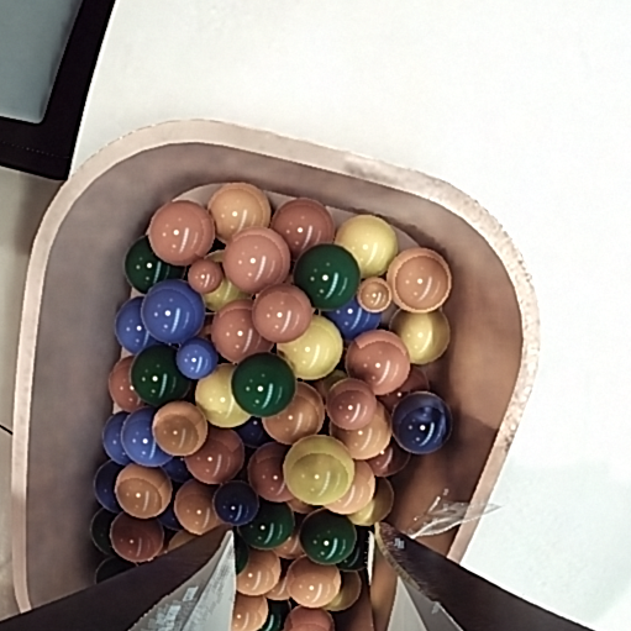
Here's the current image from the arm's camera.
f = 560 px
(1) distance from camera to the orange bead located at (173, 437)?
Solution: From where the picture was taken, the orange bead located at (173, 437) is about 0.135 m away.
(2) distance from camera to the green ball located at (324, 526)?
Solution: From where the picture was taken, the green ball located at (324, 526) is about 0.152 m away.
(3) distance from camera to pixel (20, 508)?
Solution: From where the picture was taken, pixel (20, 508) is about 0.127 m away.
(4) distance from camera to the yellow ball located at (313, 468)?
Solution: From where the picture was taken, the yellow ball located at (313, 468) is about 0.132 m away.
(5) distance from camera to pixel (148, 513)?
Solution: From where the picture was taken, pixel (148, 513) is about 0.150 m away.
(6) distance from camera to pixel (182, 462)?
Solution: From where the picture was taken, pixel (182, 462) is about 0.157 m away.
